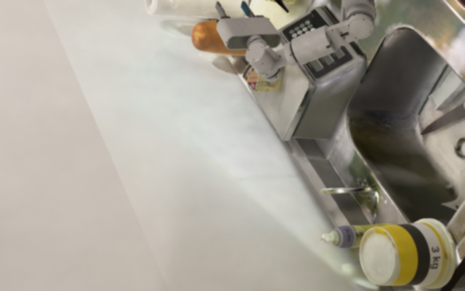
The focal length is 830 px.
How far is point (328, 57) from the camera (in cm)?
249.8
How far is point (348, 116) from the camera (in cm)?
256.0
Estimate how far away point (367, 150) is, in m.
2.53
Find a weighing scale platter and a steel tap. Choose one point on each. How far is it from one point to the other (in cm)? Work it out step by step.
Weighing scale platter: at (292, 97), depth ≈ 252.1 cm
Steel tap: at (371, 189), depth ≈ 226.4 cm
Gap in the image plane ≈ 32.9 cm
Depth gap = 252.1 - 226.4 = 25.7 cm
Distance = √(gap in the image plane² + depth gap²) = √(32.9² + 25.7²) = 41.7 cm
